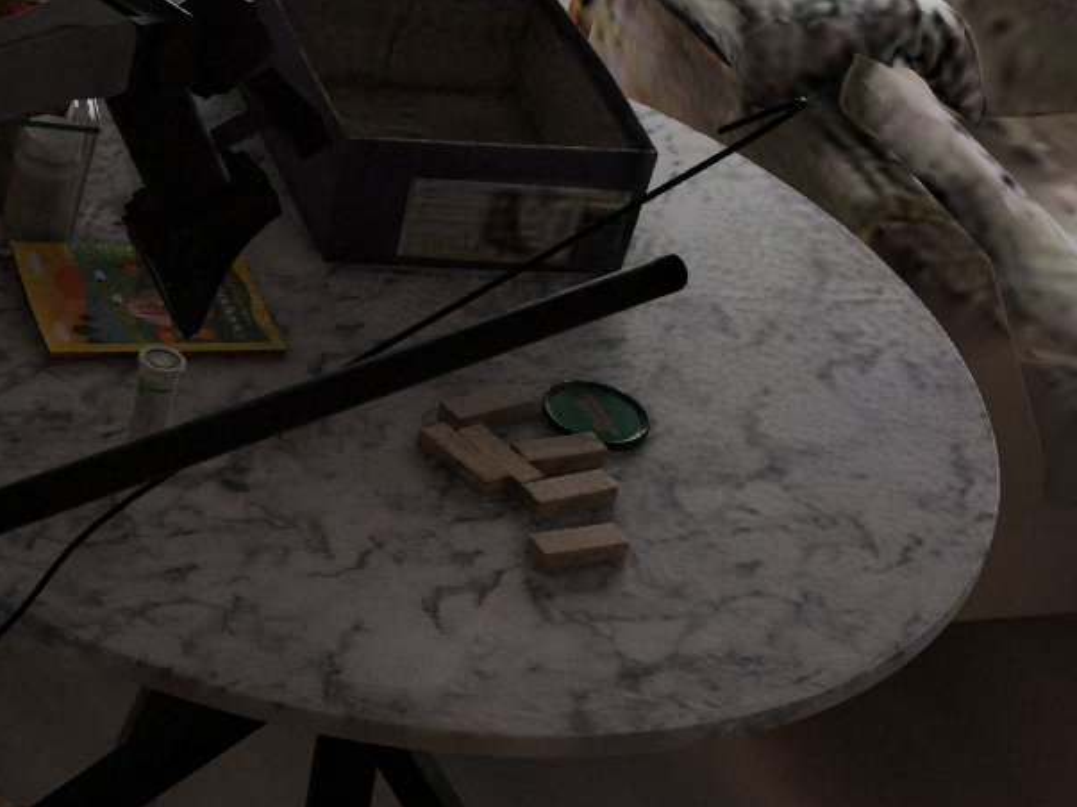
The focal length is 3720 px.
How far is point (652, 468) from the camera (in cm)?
285.8
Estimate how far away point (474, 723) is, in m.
2.533
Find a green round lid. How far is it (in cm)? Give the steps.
Pixel: (561, 400)
Endpoints: (543, 397), (648, 430)
Span in the image = sqrt((648 - 543)^2 + (430 - 397)^2) = 110 px
Real span ≈ 8.6 cm
Depth = focal length * real span / span in the image = 3720 * 8.6 / 110 = 290.8 cm
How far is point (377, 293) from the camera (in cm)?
298.3
